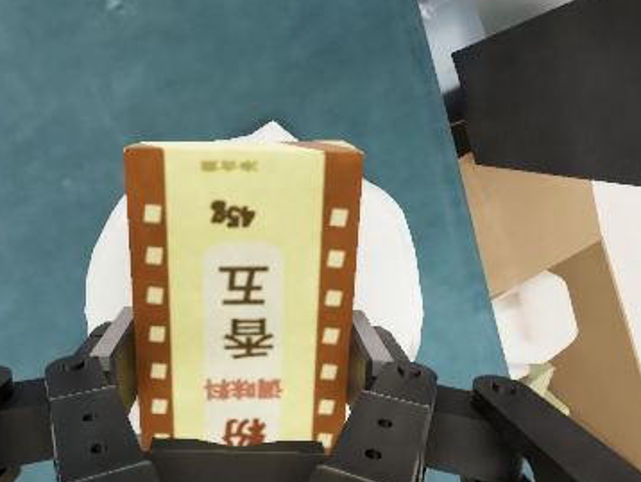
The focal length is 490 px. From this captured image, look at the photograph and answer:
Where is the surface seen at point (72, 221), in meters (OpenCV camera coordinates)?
(-0.143, -0.011, 0.258)

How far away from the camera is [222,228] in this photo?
0.13 meters

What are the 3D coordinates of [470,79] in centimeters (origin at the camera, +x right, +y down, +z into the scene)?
(16.3, -18.3, 59.1)

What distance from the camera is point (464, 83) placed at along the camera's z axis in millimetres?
608

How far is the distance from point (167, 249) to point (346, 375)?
62mm

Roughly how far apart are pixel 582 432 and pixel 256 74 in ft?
0.71

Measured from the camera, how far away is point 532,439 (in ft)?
0.31

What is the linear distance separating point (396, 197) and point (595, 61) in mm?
217

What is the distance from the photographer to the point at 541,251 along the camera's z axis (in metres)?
0.73

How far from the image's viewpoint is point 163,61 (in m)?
0.25

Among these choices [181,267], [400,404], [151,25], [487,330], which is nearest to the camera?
[400,404]

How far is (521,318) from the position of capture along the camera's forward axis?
75.7cm

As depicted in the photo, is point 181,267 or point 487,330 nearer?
point 181,267

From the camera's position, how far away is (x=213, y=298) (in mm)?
131

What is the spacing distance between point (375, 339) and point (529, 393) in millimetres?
37

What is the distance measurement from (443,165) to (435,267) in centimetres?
5.7

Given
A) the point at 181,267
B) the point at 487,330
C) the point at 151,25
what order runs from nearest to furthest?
the point at 181,267
the point at 151,25
the point at 487,330

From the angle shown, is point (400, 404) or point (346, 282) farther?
point (346, 282)

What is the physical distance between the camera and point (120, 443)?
2.81 inches

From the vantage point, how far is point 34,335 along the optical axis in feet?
0.88

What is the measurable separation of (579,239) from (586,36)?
40.0cm

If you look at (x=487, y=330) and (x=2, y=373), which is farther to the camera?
(x=487, y=330)

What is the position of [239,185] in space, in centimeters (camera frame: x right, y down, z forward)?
(-2.2, -1.4, 12.5)
